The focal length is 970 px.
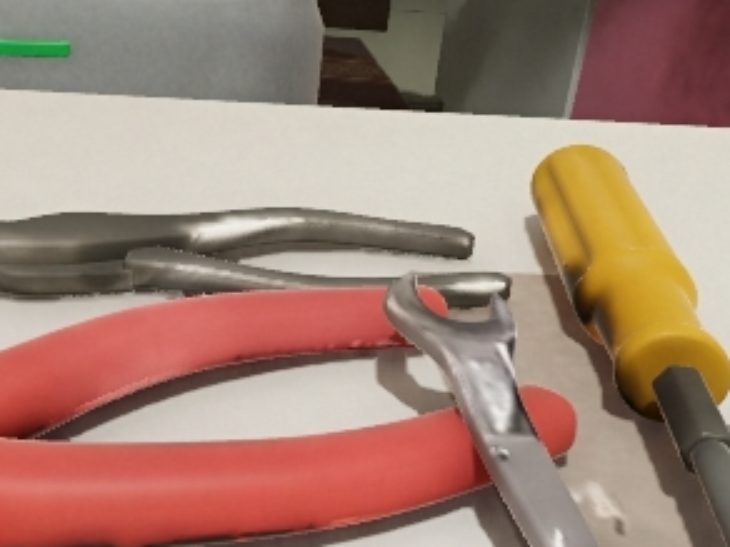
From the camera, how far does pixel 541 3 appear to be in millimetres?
1064

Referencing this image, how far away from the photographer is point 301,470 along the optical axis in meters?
0.129

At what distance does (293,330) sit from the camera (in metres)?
0.172

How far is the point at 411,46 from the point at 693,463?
188.5 cm

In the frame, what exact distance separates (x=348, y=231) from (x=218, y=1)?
48.7 centimetres

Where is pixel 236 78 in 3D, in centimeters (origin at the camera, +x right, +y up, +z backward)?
(-9.1, 13.7, -67.9)

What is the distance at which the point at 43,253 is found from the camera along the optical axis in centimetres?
18.6

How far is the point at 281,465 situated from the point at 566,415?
0.049m

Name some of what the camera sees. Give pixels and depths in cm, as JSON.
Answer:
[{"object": "slip joint pliers", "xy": [36, 251], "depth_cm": 18.5}, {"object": "yellow screwdriver", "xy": [606, 268], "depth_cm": 18.8}]

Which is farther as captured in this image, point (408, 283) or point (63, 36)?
point (63, 36)

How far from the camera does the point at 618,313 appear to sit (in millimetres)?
178

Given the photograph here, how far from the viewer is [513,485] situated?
130 mm

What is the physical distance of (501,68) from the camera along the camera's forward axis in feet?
3.884

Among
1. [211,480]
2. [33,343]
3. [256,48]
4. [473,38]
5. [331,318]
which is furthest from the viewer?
[473,38]

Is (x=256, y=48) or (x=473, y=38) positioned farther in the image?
(x=473, y=38)

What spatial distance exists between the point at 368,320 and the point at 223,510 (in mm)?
61

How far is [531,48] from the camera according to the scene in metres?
1.089

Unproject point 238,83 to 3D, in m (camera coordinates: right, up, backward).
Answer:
(-0.089, 0.134, -0.682)
